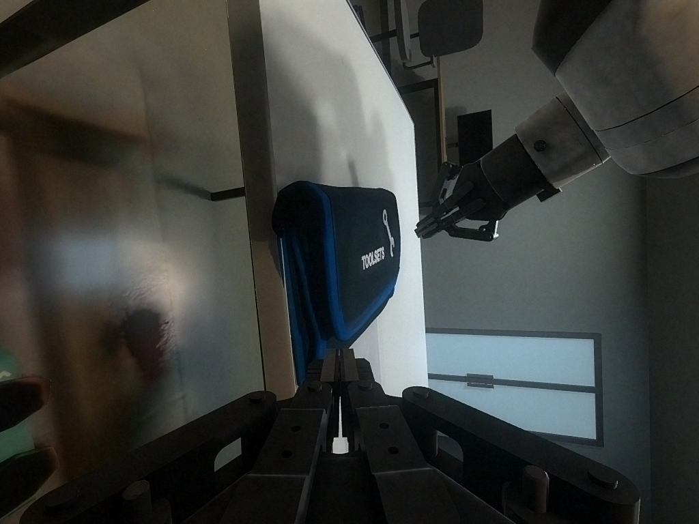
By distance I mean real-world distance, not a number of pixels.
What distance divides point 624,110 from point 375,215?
7.91 inches

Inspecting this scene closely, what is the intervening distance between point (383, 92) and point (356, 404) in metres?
0.587

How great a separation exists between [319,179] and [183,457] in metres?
0.252

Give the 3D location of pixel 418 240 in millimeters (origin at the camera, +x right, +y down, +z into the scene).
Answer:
(208, -65, 932)

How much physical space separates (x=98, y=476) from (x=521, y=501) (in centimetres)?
9.5

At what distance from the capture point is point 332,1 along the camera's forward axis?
342 millimetres

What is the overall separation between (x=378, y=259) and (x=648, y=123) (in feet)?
0.739

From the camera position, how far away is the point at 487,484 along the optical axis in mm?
80

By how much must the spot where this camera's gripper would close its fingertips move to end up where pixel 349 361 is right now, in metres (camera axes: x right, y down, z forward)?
(0.005, -0.010, -0.013)

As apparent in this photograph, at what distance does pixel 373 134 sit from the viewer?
0.483m

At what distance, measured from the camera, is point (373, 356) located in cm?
43.2

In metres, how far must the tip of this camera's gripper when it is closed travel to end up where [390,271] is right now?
0.228

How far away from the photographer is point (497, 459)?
77 millimetres

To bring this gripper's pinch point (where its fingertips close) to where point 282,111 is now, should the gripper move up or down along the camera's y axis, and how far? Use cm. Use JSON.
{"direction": "up", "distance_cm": 16.7}

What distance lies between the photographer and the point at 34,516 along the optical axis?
59 millimetres

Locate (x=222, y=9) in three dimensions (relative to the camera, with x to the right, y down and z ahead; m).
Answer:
(-0.509, -1.017, 1.247)

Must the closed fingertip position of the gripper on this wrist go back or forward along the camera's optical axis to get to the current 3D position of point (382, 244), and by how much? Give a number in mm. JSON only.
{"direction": "forward", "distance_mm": 181}

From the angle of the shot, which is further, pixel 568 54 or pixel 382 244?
pixel 382 244

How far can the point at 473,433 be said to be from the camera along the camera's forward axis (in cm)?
8.2

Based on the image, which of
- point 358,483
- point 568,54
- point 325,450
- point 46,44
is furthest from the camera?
point 46,44

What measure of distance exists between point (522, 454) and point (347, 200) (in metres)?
0.198

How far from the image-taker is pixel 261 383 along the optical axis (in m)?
1.377

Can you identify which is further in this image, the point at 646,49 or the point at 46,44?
the point at 46,44

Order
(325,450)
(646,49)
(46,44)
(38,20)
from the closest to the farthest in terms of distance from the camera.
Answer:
(325,450) → (646,49) → (38,20) → (46,44)

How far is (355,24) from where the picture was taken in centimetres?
41.9

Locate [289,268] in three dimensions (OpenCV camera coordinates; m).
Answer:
(-0.045, 0.005, 0.229)

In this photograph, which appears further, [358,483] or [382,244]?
[382,244]
